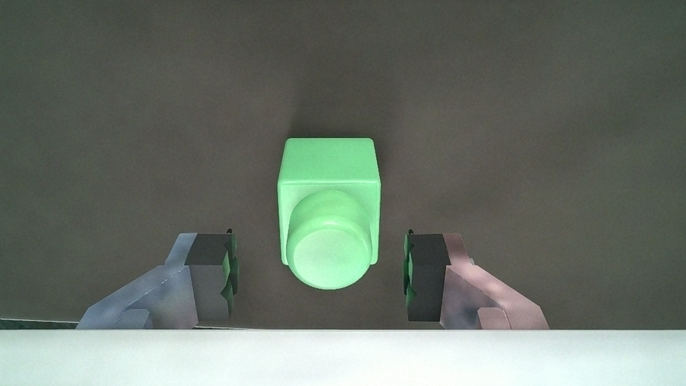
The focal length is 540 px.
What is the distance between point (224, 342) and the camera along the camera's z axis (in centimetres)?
9.7

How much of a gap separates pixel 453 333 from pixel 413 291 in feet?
0.127

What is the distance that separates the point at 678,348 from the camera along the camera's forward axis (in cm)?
9.5

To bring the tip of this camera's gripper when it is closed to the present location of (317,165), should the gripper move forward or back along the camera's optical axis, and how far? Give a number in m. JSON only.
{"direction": "forward", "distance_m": 0.021}

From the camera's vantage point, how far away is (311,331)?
0.329ft

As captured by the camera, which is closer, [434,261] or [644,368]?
[644,368]

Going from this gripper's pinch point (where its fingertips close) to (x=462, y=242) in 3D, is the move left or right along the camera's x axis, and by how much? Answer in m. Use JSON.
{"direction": "right", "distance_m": 0.037}

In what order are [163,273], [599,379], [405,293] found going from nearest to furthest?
1. [599,379]
2. [163,273]
3. [405,293]

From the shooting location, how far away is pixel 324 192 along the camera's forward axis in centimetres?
16.3

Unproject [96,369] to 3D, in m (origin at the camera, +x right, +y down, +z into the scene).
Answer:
(-0.041, 0.030, 0.091)

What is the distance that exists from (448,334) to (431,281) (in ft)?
0.115

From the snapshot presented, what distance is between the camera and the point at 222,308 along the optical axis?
0.455 feet

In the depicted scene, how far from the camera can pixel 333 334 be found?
0.325 ft

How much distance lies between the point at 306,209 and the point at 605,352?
0.288 feet

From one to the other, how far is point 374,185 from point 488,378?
83mm

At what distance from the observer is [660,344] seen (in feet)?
0.316

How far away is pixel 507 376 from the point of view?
0.090 metres

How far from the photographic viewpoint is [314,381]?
0.089 m

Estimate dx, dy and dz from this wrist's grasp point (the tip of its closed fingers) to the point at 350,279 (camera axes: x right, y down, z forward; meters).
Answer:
(0.009, 0.008, 0.006)

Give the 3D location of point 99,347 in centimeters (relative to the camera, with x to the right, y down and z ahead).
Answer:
(-4.3, 2.7, 9.5)

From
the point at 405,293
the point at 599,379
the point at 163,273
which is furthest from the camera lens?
the point at 405,293

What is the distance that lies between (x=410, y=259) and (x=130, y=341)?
2.65 inches

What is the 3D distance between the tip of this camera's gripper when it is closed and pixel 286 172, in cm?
3.1

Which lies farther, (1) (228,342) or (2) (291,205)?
(2) (291,205)

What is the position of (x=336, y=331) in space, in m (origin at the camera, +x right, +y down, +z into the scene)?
(-0.001, 0.026, 0.100)

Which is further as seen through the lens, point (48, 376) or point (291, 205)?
point (291, 205)
